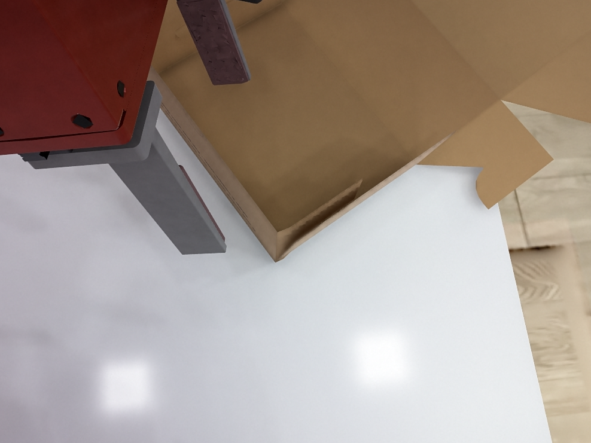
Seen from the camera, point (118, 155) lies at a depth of 6.9in.
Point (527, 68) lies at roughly 17.4in from the camera.
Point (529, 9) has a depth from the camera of 17.7in.
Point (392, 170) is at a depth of 17.2in.
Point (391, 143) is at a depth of 17.4in.
